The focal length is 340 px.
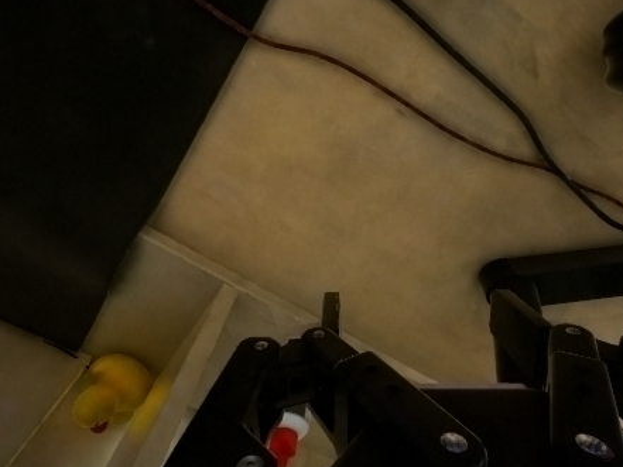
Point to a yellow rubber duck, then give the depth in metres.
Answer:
(113, 398), 0.415 metres

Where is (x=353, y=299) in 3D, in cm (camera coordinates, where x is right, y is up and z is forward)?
(4.9, -7.5, 38.4)

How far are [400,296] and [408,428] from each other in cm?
31.6

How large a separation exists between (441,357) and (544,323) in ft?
1.08

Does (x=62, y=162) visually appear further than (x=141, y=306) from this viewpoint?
No

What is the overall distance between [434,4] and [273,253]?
25.3 centimetres

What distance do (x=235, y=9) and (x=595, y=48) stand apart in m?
0.26

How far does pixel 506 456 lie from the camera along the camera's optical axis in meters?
0.07

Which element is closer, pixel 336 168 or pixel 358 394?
pixel 358 394

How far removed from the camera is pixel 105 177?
13.10 inches

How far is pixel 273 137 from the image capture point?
29.8 centimetres

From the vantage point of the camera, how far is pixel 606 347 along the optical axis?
0.11 metres

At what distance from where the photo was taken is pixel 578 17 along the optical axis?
227 millimetres

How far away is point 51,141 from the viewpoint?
321mm

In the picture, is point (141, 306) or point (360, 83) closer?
point (360, 83)

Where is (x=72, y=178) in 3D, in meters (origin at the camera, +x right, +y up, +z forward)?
(-0.219, 0.051, 0.331)

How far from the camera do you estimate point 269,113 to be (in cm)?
28.8

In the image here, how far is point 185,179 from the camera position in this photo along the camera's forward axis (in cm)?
33.0
